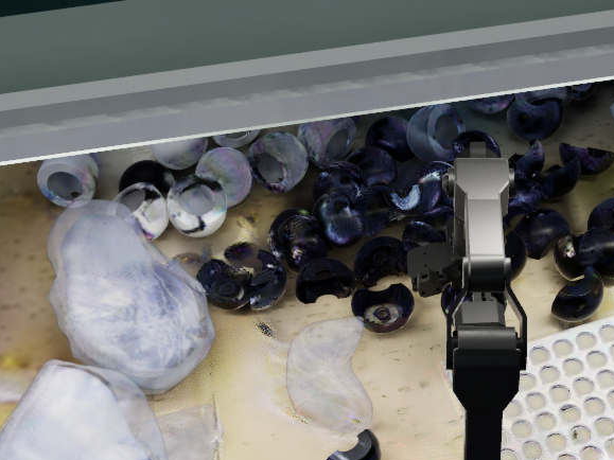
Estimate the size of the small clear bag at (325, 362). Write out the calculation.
Physical size ≈ 14.6 cm
Edges: (321, 320), (333, 430)
Apparent size = √((333 − 321)² + (430 − 320)²) = 111 px
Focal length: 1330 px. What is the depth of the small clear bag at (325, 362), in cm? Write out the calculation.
Distance from the camera = focal length × physical size ÷ apparent size = 1330 × 14.6 ÷ 111 = 174.9 cm
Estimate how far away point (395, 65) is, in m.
1.360
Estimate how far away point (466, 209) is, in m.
1.471
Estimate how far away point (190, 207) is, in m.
1.946
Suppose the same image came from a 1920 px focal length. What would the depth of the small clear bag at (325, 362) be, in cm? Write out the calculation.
Distance from the camera = focal length × physical size ÷ apparent size = 1920 × 14.6 ÷ 111 = 252.5 cm
